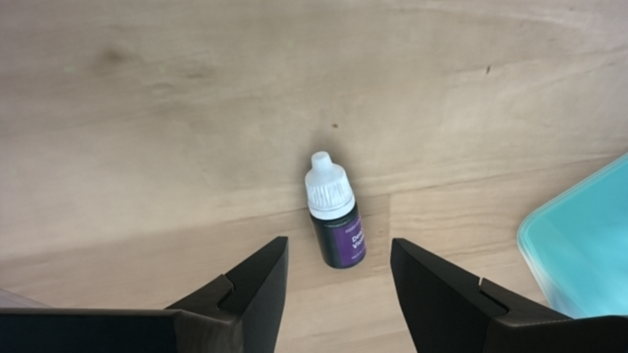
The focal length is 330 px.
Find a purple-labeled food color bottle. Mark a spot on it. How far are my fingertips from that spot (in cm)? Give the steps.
Where the fingertips would meet: pixel (339, 253), depth ~ 11.0 cm
Purple-labeled food color bottle: pixel (338, 235), depth ~ 11.8 cm
Forward = object depth - fingertip depth = 11.8 - 11.0 = 0.8 cm
Right of the fingertips ~ 0.0 cm
Down from the fingertips ~ -0.5 cm
Straight-line distance = sqrt(forward**2 + right**2 + down**2) = sqrt(0.8**2 + 0.0**2 + (-0.5)**2) = 0.9 cm
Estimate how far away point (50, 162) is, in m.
0.108
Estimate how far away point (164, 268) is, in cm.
13.6
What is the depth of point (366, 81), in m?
0.111
